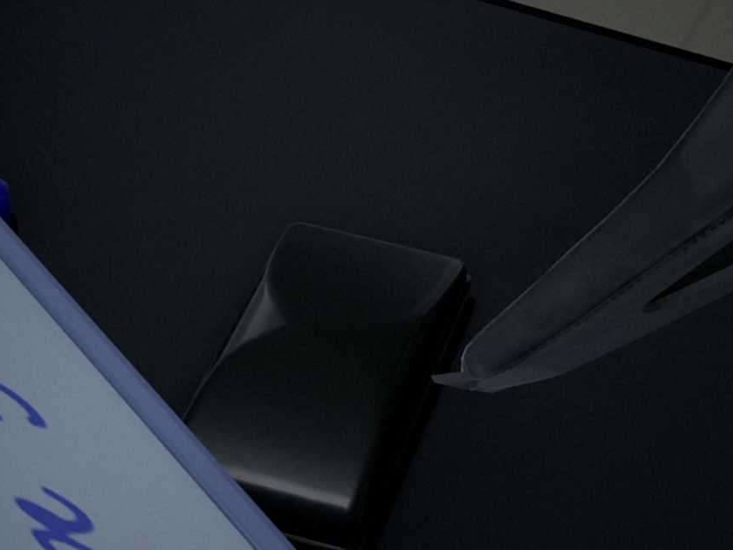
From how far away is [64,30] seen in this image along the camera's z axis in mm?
656

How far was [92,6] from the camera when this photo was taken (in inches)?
26.25

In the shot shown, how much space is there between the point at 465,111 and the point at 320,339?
0.143 metres

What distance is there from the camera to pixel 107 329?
0.550m

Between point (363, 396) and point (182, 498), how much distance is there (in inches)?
6.85

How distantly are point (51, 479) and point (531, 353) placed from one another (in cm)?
11.1

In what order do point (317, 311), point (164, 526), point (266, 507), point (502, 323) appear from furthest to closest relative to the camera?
point (317, 311), point (266, 507), point (164, 526), point (502, 323)

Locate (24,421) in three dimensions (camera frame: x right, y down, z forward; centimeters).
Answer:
(-5.4, 2.3, 31.2)

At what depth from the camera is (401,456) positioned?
1.692 feet

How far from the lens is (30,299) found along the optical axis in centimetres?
36.4

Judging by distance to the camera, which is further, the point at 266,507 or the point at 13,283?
the point at 266,507

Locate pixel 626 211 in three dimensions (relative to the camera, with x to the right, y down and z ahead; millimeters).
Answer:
(27, -7, 203)

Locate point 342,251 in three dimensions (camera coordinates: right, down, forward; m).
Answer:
(-0.007, -0.007, 0.547)

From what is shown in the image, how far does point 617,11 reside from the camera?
1.998 meters

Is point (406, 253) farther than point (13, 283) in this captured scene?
Yes

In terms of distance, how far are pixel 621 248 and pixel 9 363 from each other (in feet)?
0.504

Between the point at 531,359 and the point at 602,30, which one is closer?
the point at 531,359

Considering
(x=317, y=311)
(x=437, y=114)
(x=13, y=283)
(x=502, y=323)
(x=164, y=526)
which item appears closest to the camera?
(x=502, y=323)

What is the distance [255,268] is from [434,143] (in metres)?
0.081

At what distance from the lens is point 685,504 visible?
50.9 centimetres

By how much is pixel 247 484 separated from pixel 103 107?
0.183 m

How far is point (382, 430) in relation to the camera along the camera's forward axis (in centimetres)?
49.5

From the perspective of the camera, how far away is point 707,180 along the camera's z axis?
19.7cm
